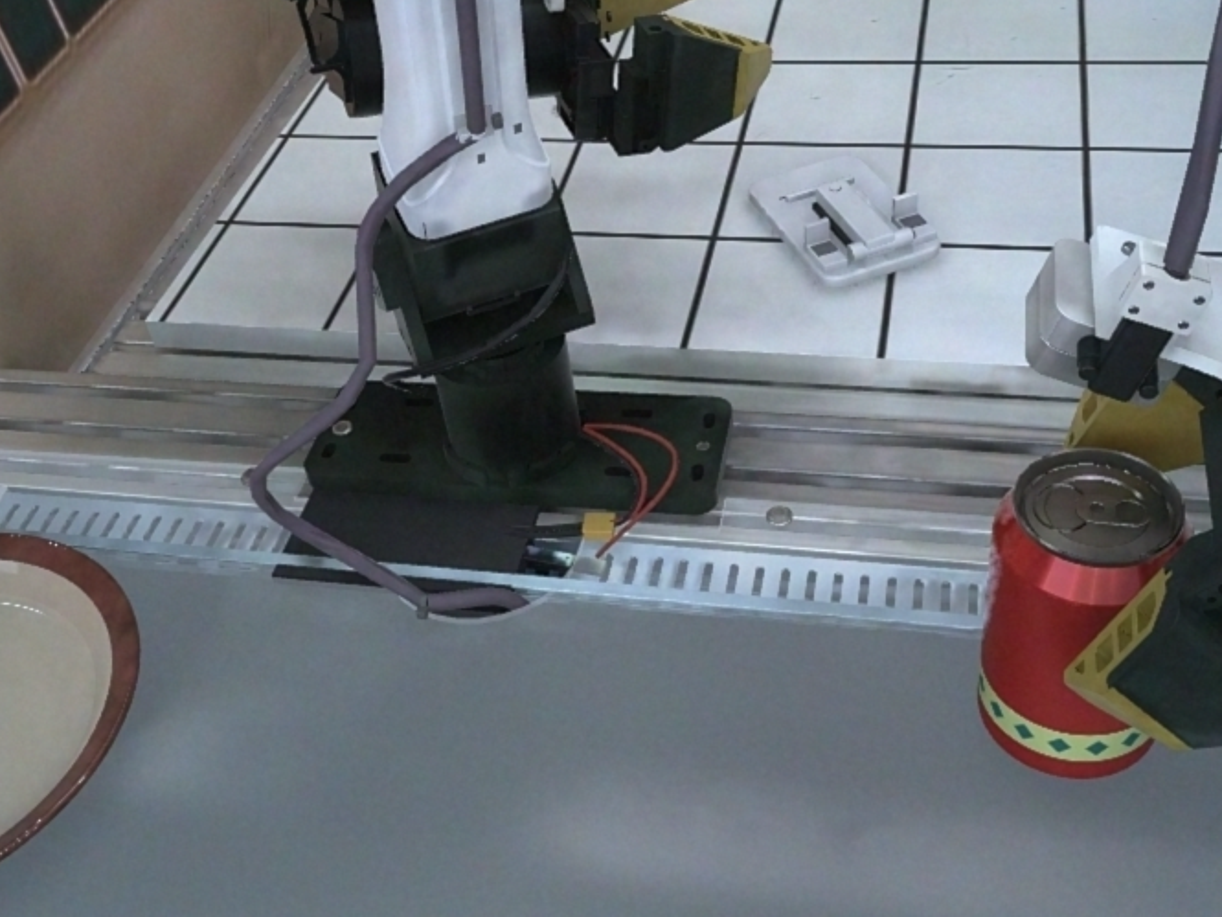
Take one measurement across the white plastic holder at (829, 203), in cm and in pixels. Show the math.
True span ~ 7.4 cm
Edge pixels: (783, 239), (916, 197)
Apparent span = sqrt((916 - 783)**2 + (239 - 197)**2) = 139 px
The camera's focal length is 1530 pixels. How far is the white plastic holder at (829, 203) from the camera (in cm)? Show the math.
Depth = focal length * true span / apparent span = 1530 * 7.4 / 139 = 81.5 cm
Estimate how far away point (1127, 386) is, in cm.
43.7
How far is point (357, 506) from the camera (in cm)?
72.3
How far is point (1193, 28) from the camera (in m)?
0.966
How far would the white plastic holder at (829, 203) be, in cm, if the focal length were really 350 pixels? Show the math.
Depth = focal length * true span / apparent span = 350 * 7.4 / 139 = 18.6 cm
